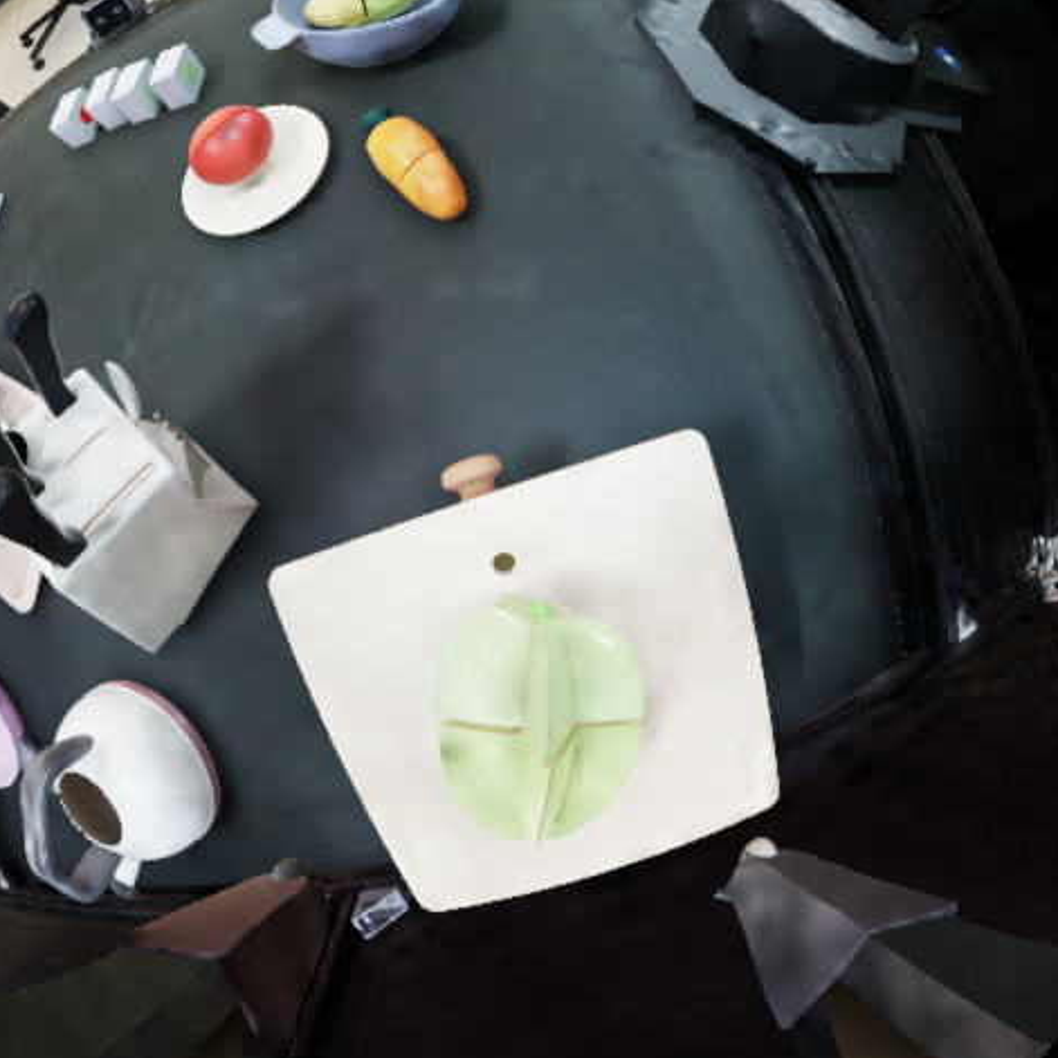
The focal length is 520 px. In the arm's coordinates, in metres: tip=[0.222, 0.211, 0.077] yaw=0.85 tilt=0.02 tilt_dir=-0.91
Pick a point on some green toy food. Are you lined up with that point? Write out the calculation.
Green toy food: at (546, 657)
Going straight down, the gripper lands at: (517, 736)
Offset right in the picture ≈ 0.005 m
Offset up in the picture ≈ 0.026 m
Picture right, in the arm's axes = (cos(yaw), sin(yaw)) = (cos(0.85), sin(0.85)) = (0.660, 0.751)
Picture up, in the arm's axes = (-sin(yaw), cos(yaw)) = (-0.751, 0.660)
Move = offset right * picture right + offset up * picture up = 0.005 * (0.660, 0.751) + 0.026 * (-0.751, 0.660) = (-0.016, 0.021) m
Target = tip + move = (0.222, 0.211) + (-0.016, 0.021) = (0.206, 0.232) m
Distance to move = sqrt((-0.016)^2 + 0.021^2) = 0.026 m
Lined up (within 0.02 m)? 0.026 >= 0.02, so no
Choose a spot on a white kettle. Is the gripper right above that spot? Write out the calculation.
White kettle: at (111, 776)
Going straight down, the gripper lands at: (517, 736)
Offset right in the picture ≈ -0.221 m
Offset up in the picture ≈ -0.093 m
Picture right, in the arm's axes = (cos(yaw), sin(yaw)) = (cos(0.85), sin(0.85)) = (0.660, 0.751)
Picture up, in the arm's axes = (-sin(yaw), cos(yaw)) = (-0.751, 0.660)
Move = offset right * picture right + offset up * picture up = -0.221 * (0.660, 0.751) + (-0.093) * (-0.751, 0.660) = (-0.076, -0.227) m
Target = tip + move = (0.222, 0.211) + (-0.076, -0.227) = (0.146, -0.016) m
Distance to move = sqrt((-0.076)^2 + (-0.227)^2) = 0.239 m
Lined up (within 0.02 m)? 0.239 >= 0.02, so no
